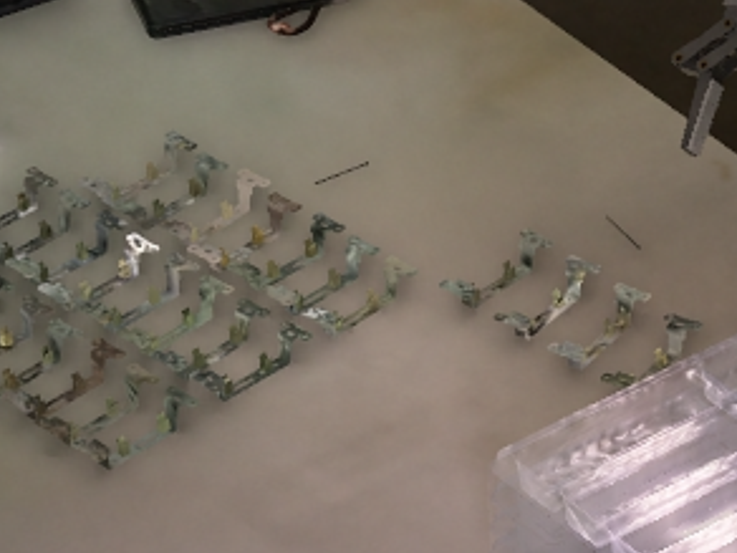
(1) Estimate the real-world distance between point (x=316, y=157) and point (x=74, y=273). Tell me briefly.
Solution: Around 0.24 m.
(2) How far from the camera would you say point (x=74, y=273) is? Tell me briefly.
Solution: Roughly 4.26 m from the viewpoint.
(3) Q: distance between point (x=654, y=342) and point (x=170, y=372)? Answer in a sentence.
Solution: They're about 0.37 m apart.
